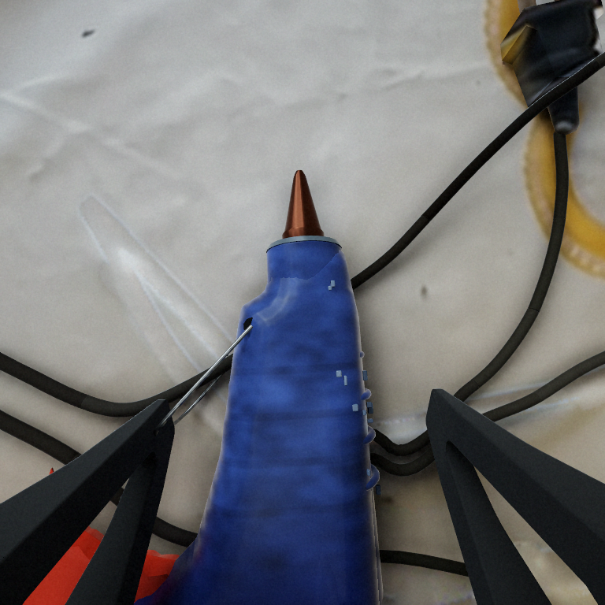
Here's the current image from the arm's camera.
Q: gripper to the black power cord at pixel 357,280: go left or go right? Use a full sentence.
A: To line up with the black power cord at pixel 357,280, the gripper must shift right.
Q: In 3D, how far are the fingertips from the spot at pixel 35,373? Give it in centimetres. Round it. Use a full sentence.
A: Measured from the fingertips, the spot at pixel 35,373 is 9 centimetres away.
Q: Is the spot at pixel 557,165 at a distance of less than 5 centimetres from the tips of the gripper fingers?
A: No
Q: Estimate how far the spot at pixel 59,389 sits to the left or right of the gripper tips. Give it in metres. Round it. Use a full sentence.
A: Compared with the fingertips, the spot at pixel 59,389 sits off to the side by 0.08 metres left.
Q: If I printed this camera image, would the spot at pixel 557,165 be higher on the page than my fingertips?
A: Yes.
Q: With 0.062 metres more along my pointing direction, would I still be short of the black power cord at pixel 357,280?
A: No
